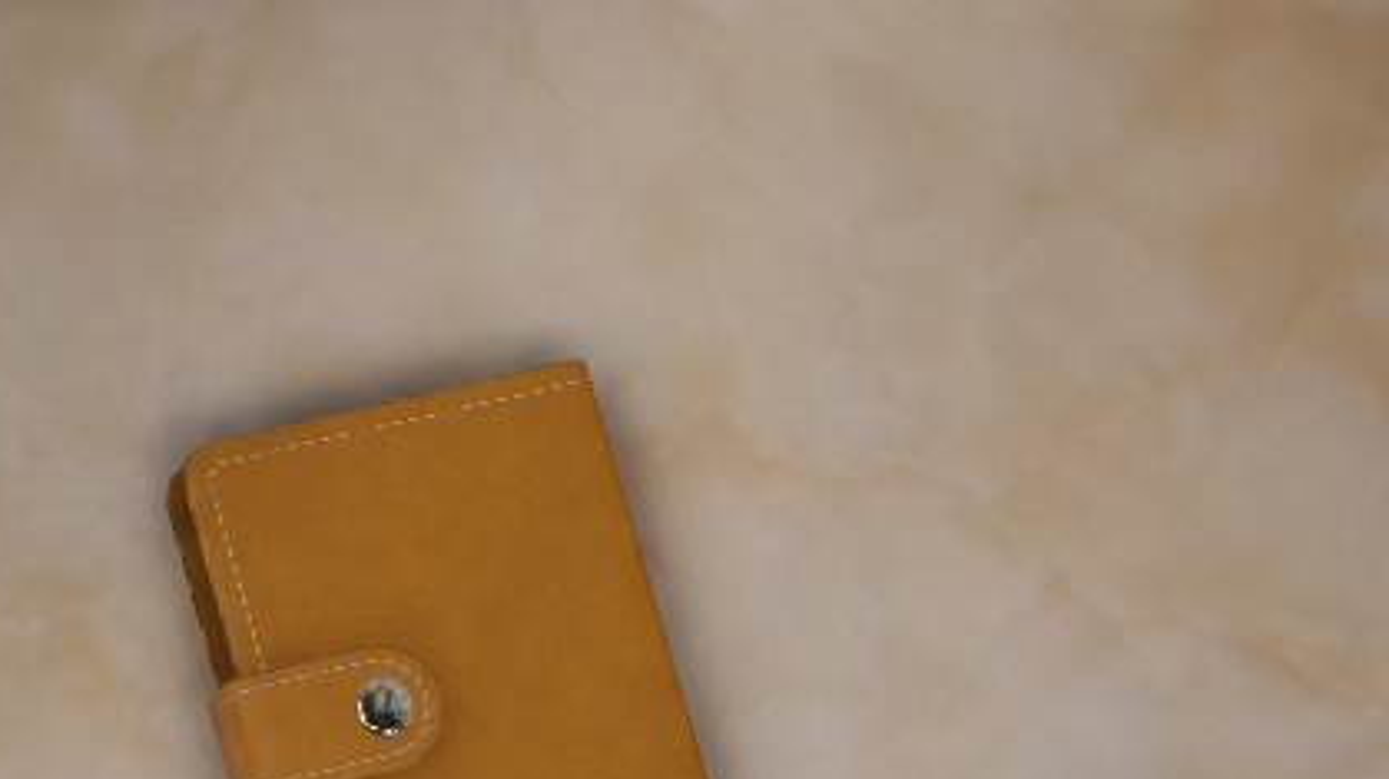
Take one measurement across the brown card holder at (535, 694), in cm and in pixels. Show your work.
True size: about 8.0 cm
Edge pixels: (222, 765), (665, 639)
Size in the image = sqrt((665 - 222)^2 + (765 - 639)^2) = 461 px
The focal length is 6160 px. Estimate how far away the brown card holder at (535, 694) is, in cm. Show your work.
Depth = focal length * true size / size in the image = 6160 * 8.0 / 461 = 106.9 cm
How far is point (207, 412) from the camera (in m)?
1.059
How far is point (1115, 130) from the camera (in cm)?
110.6
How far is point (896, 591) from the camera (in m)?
1.079
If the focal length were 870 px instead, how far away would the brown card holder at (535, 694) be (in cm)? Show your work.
Depth = focal length * true size / size in the image = 870 * 8.0 / 461 = 15.1 cm
